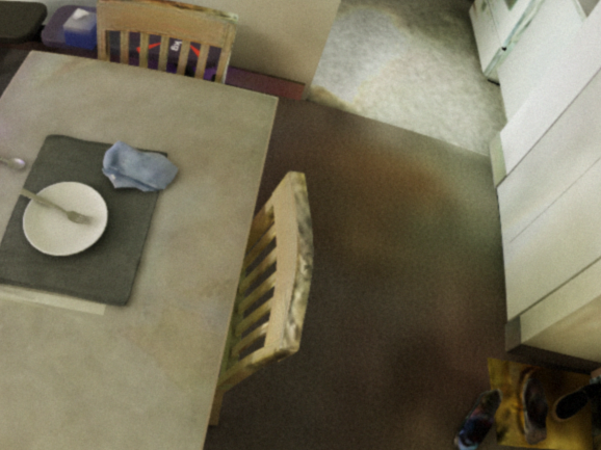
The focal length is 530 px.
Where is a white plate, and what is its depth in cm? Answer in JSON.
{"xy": [56, 232], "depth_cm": 114.0}
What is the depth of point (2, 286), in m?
1.08
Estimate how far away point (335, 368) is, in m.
1.93
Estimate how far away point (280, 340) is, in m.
1.00
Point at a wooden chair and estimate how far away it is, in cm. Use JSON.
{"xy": [290, 192], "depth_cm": 114.4}
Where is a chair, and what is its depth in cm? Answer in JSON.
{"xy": [186, 27], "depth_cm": 138.8}
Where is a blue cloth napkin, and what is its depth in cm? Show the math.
Location: (120, 173)
Edges: (104, 159), (171, 181)
Span in the image = √((171 − 104)² + (181 − 159)²) = 71 px
True span ≈ 17.1 cm
Distance from the camera = focal length × true span / span in the image = 530 × 17.1 / 71 = 127.6 cm
